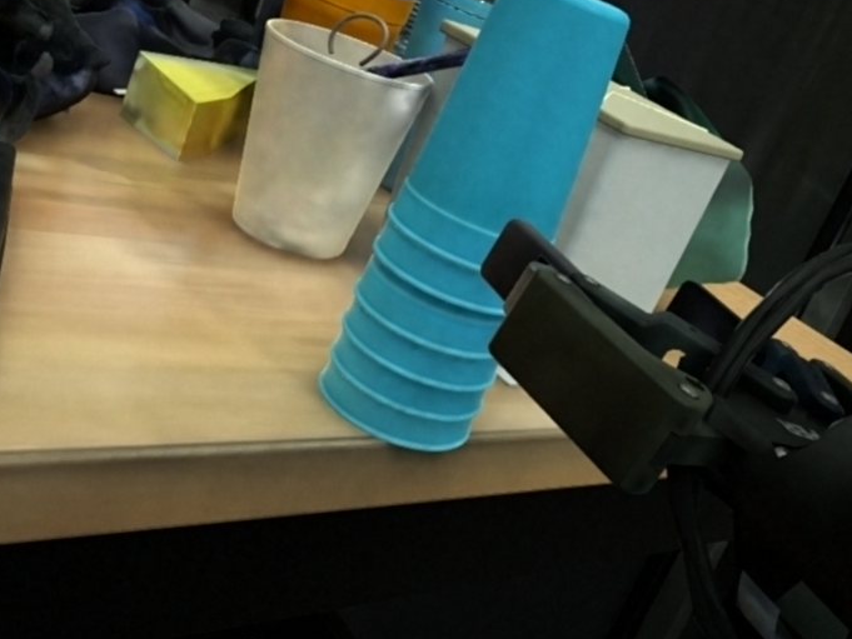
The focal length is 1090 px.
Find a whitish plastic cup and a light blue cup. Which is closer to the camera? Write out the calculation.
Whitish plastic cup: pixel (337, 128), depth ≈ 60.3 cm
Light blue cup: pixel (527, 109), depth ≈ 43.5 cm
Comparison: 43.5 < 60.3
Closer: light blue cup
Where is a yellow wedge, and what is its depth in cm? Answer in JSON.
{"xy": [190, 105], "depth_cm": 70.9}
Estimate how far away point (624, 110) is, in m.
0.580
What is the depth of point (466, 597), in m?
1.534
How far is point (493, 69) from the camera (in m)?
0.438
